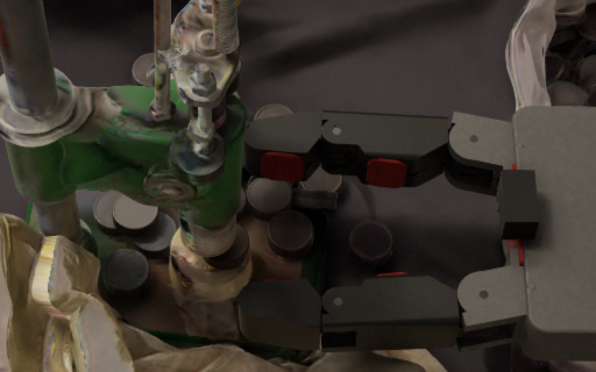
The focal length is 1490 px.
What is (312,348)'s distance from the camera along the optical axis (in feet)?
3.24

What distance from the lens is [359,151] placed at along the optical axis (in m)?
1.03

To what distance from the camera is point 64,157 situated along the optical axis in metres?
0.93

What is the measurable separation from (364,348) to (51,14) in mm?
411

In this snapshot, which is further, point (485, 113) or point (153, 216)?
point (485, 113)

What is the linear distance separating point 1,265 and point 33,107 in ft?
0.37

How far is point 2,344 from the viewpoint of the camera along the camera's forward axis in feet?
2.95

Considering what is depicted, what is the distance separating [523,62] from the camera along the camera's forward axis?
117.7 centimetres

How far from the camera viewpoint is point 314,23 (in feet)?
4.00

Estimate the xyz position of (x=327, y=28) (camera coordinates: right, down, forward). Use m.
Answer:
(0.024, -0.129, 1.218)

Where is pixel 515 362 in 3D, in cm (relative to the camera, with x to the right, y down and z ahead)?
(17.3, 14.0, 118.7)

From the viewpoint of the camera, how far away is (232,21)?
2.635 ft

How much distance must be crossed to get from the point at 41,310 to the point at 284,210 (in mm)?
207

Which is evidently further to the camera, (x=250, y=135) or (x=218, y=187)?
(x=250, y=135)

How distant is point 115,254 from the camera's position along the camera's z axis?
1.06m

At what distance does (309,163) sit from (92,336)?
20.5 cm

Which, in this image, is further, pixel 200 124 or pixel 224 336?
pixel 224 336

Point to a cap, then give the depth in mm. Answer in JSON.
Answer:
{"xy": [116, 272], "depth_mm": 1048}
